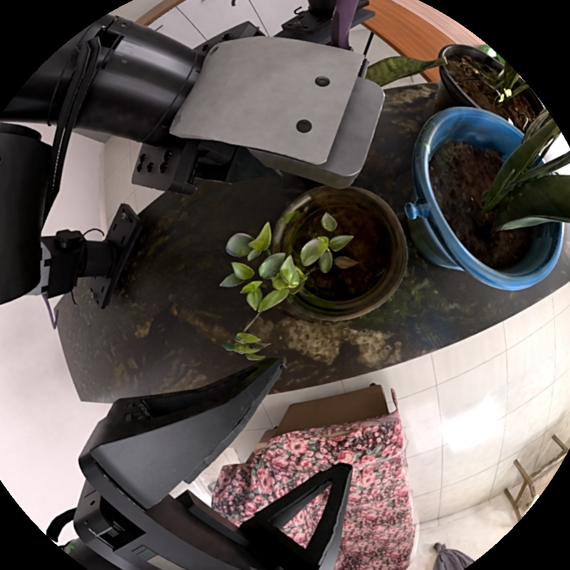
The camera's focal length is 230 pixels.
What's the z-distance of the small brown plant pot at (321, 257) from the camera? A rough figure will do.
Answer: Around 18 cm.
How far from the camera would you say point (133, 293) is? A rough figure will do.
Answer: Around 34 cm.
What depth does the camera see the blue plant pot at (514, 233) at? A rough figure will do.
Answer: Around 12 cm.
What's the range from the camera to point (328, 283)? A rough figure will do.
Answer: Around 22 cm.
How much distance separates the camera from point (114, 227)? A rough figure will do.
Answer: Around 31 cm.
